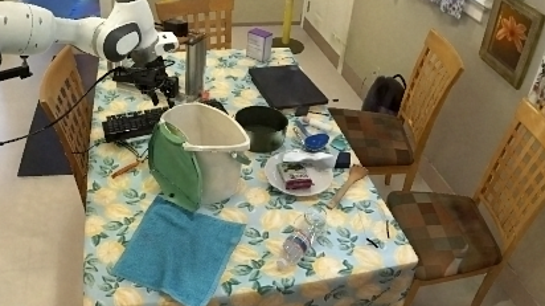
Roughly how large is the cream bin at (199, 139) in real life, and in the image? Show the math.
True span: about 30.8 cm
Edge pixels: (173, 202), (219, 110)
Apparent span = sqrt((219 - 173)^2 + (202 - 110)^2) = 103 px
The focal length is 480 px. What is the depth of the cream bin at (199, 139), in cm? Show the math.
Distance = focal length * true span / apparent span = 480 * 30.8 / 103 = 143.5 cm
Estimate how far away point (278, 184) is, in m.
1.483
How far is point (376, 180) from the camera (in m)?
2.752
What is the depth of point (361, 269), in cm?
125.3
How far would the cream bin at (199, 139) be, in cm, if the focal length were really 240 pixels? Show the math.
Distance = focal length * true span / apparent span = 240 * 30.8 / 103 = 71.8 cm
